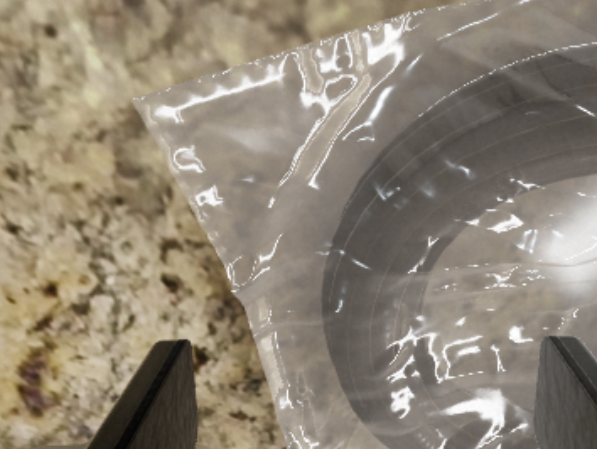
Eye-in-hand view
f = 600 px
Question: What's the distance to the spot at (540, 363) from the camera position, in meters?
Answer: Approximately 0.106m.

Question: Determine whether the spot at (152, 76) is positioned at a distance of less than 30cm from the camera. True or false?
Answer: True

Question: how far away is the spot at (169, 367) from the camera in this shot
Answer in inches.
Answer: About 3.9in.

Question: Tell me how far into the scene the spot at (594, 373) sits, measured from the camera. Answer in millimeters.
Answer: Roughly 90mm.

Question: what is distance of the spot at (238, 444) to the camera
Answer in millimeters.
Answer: About 208mm.

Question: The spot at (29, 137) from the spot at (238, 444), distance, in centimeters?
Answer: Around 11.9cm, point to point.

